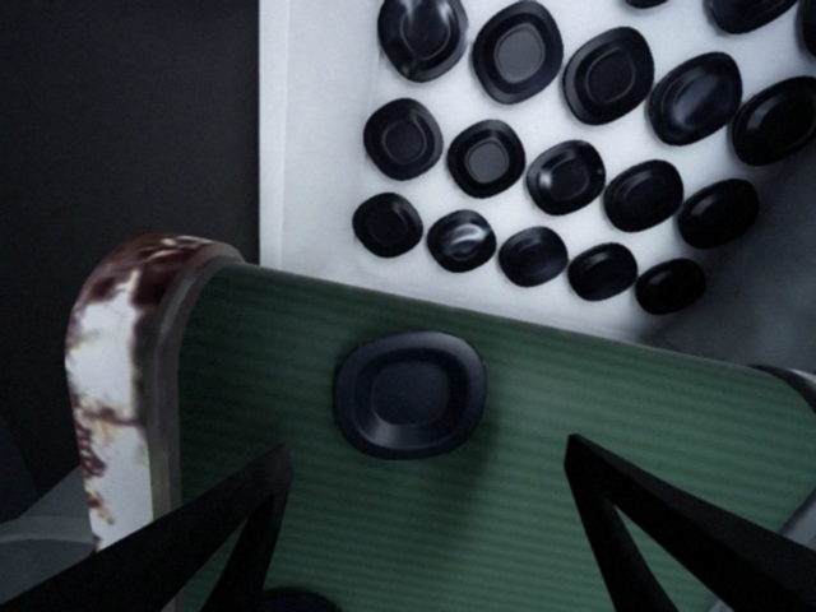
In the gripper's frame, the black disc near (529, 36)'s up/down displacement from the approach line is 7.3 in up.
Pointing the TCP at the point at (278, 65) means moving it in the image up.
The off-center distance of the rounded disc near (435, 372) from the gripper centerline is 0.2 in to the right.
Depth-wise, along the approach, the black disc near (529, 36) lies in front of the fingers by 8.4 in.
